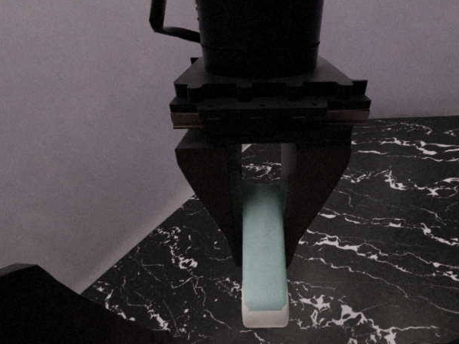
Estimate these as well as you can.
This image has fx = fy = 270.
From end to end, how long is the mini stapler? ~2.7 inches
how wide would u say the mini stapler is ~0.8 inches
